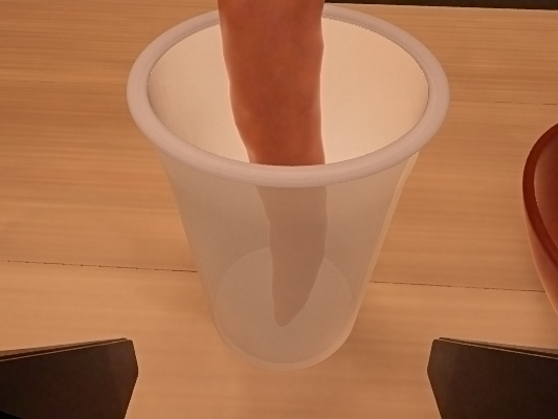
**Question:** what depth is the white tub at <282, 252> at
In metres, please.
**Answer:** Maybe 0.140 m.

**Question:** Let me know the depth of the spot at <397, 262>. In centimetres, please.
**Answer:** The depth is 24.7 cm.

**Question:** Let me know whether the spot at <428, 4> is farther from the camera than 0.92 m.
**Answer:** no

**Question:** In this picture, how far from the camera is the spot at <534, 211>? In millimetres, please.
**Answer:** Somewhere near 173 mm.

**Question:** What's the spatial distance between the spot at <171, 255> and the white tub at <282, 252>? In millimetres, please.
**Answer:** ~123 mm

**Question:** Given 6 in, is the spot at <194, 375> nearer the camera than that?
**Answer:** no

